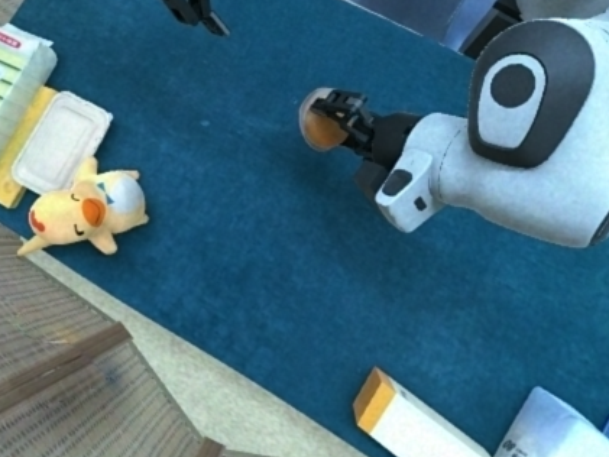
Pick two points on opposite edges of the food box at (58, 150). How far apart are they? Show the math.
Actual size ≈ 18.9 cm
Edge pixels: (34, 190), (88, 101)
Apparent size = √((88 − 34)² + (190 − 101)²) = 104 px
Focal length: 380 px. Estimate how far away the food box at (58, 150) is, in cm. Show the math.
Depth = focal length × actual size / apparent size = 380 × 18.9 / 104 = 69.1 cm
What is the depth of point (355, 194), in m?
0.691
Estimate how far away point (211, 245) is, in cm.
69.1
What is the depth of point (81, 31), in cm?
77.0
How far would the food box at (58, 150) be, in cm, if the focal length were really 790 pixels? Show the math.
Depth = focal length × actual size / apparent size = 790 × 18.9 / 104 = 143.6 cm
